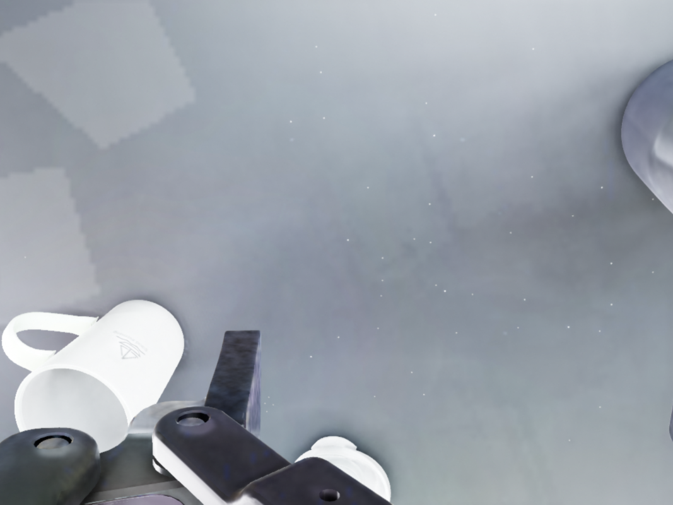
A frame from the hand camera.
Q1. Distance between the surface at (x=143, y=488) and the surface at (x=542, y=409) please
Tell me briefly.
A1. About 53.2 cm.

Q2. Distance between the surface at (x=122, y=106) and the surface at (x=672, y=164) please
Tell me briefly.
A2. About 37.3 cm.

Q3. Distance between the surface at (x=247, y=300) and the surface at (x=378, y=139) please
Tell me briefly.
A3. About 16.4 cm.

Q4. Depth reading at the surface at (x=122, y=106)? Tell me briefly.
A4. Close to 56.3 cm.

Q5. The surface at (x=542, y=409) is it farther from camera than the surface at (x=143, y=488)? True or false?
A5. True

Q6. Can you tell how far the surface at (x=378, y=139) is from the camera? Answer in a sentence.
A6. It's 54.4 cm away.

